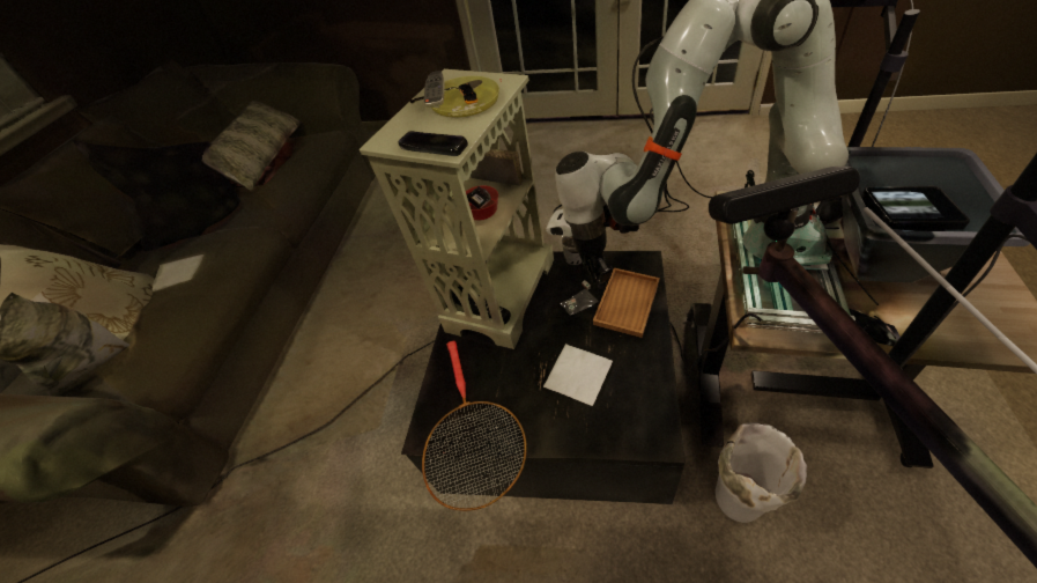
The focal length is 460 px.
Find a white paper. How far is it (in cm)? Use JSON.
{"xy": [577, 376], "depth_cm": 142.9}
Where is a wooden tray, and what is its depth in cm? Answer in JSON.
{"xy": [616, 308], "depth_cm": 159.2}
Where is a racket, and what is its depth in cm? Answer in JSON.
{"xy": [454, 353], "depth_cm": 148.9}
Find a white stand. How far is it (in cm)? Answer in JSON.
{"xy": [487, 272], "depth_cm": 127.2}
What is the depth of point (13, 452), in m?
1.090
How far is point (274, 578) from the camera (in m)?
1.436
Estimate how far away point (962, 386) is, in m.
1.727
